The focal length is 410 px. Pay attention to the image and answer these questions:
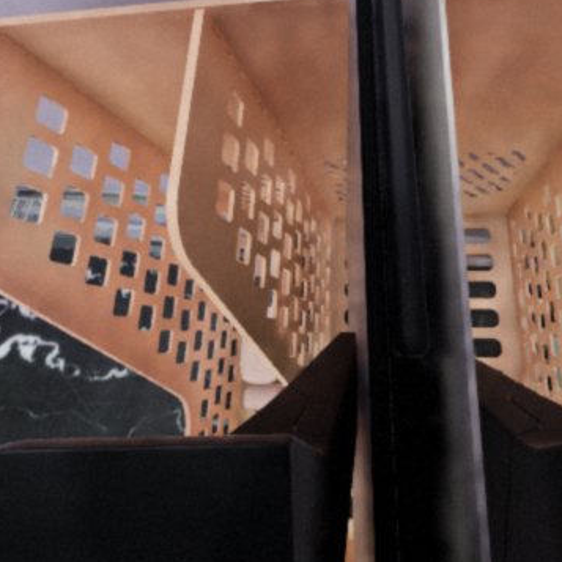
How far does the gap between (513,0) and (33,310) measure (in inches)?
8.42

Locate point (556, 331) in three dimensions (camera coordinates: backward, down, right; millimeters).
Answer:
(-240, 26, 178)

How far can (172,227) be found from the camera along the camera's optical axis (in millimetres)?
126

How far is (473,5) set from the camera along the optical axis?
0.110m

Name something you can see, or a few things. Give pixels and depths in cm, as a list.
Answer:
- flat black-grey slab (417,293): 5.7 cm

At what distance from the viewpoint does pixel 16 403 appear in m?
0.467

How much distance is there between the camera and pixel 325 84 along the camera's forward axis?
166 mm

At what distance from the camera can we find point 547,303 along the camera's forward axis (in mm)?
254

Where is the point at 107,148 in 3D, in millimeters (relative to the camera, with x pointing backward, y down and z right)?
(-214, -74, -83)

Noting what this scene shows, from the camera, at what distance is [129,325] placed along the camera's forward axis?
0.243 m

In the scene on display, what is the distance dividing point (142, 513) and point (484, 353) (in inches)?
13.94

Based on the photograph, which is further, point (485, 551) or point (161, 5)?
point (161, 5)

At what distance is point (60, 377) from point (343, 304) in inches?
11.04

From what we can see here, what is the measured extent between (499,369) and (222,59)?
0.316 meters

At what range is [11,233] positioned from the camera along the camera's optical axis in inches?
6.84

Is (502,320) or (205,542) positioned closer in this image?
(205,542)

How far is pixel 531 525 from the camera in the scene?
0.053m

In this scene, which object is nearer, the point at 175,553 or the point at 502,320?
the point at 175,553
